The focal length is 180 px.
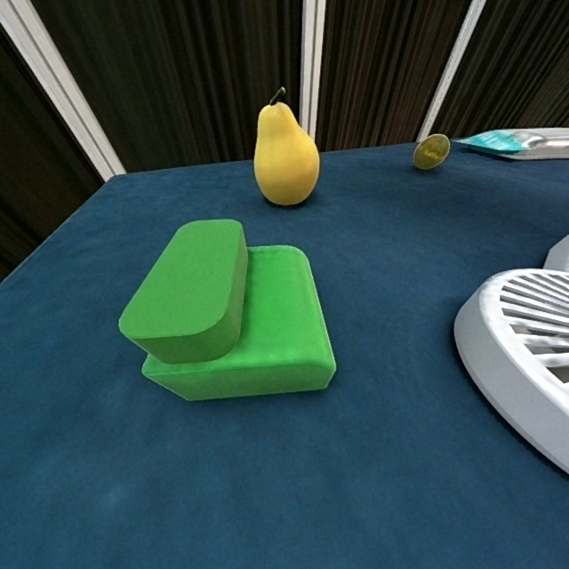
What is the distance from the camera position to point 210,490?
2.37 inches

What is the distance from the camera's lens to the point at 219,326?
47mm

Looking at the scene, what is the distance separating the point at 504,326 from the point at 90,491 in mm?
160

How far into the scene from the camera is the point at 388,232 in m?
0.172

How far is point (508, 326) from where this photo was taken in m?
0.069

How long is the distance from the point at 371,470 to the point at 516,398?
2.24 inches

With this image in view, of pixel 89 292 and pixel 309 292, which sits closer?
pixel 309 292

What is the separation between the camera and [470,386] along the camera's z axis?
0.264 feet

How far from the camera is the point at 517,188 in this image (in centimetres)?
24.8

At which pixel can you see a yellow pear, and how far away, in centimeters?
[276,167], 17.9 centimeters

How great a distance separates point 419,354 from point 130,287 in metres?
0.183

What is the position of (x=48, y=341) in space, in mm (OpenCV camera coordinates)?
(-130, 32, 99)

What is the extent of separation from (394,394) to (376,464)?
0.027 meters

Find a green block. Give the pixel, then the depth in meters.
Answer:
(242, 335), 0.061 meters

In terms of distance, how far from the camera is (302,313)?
0.067 meters

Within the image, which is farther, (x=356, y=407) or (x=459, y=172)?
(x=459, y=172)

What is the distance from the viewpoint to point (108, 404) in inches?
3.07

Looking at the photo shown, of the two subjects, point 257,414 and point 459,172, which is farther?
point 459,172

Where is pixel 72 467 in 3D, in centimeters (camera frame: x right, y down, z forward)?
(-7.6, 6.6, 6.5)
